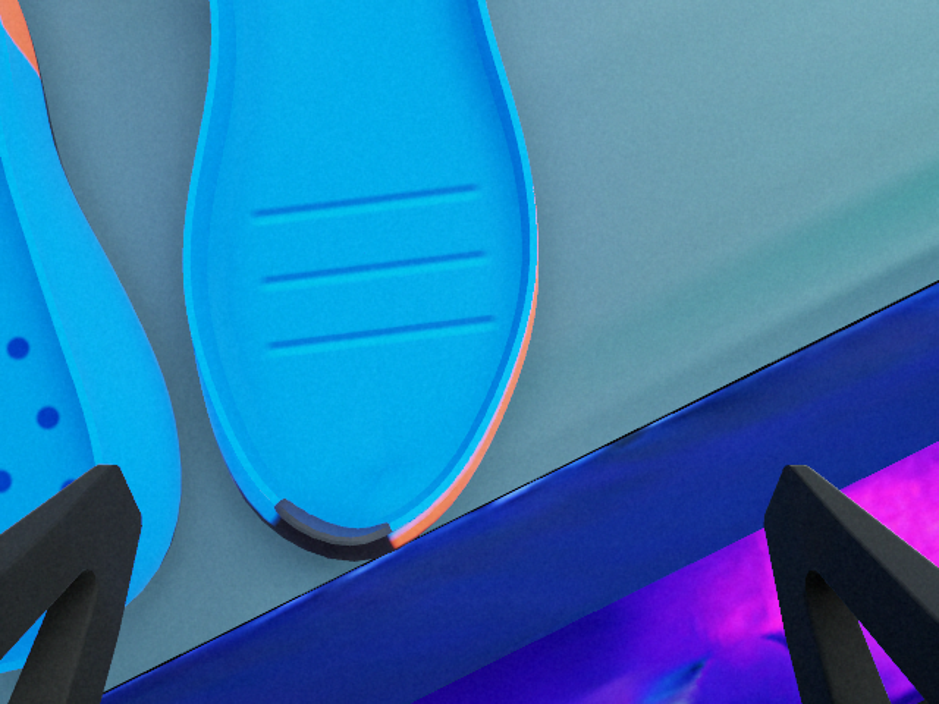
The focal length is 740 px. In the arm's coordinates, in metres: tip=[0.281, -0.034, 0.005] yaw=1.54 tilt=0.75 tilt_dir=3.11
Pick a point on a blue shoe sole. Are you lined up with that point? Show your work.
Blue shoe sole: pixel (300, 165)
Where the gripper would land if lowered straight down: (457, 456)
Offset right in the picture ≈ -0.040 m
Offset up in the picture ≈ 0.073 m
Picture right, in the arm's axes = (cos(yaw), sin(yaw)) = (cos(1.54), sin(1.54)) = (0.031, 1.000)
Picture up, in the arm's axes = (-sin(yaw), cos(yaw)) = (-1.000, 0.031)
Move = offset right × picture right + offset up × picture up = -0.040 × (0.031, 1.000) + 0.073 × (-1.000, 0.031) = (-0.074, -0.038) m
New position = tip + move = (0.281, -0.034) + (-0.074, -0.038) = (0.207, -0.072) m
Distance to move = √((-0.074)² + (-0.038)²) = 0.083 m
Lined up (within 0.02 m)? 0.083 ≥ 0.02, so no
